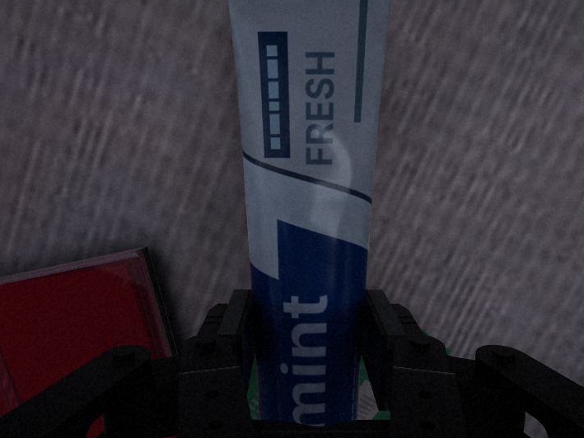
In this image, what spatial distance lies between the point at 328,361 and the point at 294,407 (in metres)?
0.018

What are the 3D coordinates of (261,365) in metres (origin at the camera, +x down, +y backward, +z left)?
(0.046, -0.149, 0.010)

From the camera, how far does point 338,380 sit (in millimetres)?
145

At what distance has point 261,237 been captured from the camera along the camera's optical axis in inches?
5.62

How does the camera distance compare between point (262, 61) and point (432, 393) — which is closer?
point (432, 393)

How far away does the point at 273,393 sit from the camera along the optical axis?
0.482 feet

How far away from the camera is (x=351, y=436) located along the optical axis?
0.083 metres

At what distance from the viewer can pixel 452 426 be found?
7.7cm

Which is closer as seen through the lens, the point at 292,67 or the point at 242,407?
the point at 242,407

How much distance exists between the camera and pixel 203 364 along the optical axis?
0.106 meters

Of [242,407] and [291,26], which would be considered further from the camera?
[291,26]

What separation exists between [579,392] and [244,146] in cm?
10.4

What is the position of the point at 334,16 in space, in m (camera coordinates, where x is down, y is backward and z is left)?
(-0.059, -0.137, -0.012)

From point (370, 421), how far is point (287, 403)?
6.1 cm

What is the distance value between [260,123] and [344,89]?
0.026m

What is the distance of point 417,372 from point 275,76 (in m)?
0.090

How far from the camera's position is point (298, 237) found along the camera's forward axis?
13.9 cm

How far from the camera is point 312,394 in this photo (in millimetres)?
143

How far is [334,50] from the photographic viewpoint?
0.449 feet

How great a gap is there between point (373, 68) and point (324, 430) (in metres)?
0.099

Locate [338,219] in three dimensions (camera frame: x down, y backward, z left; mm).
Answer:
(0, -140, -14)
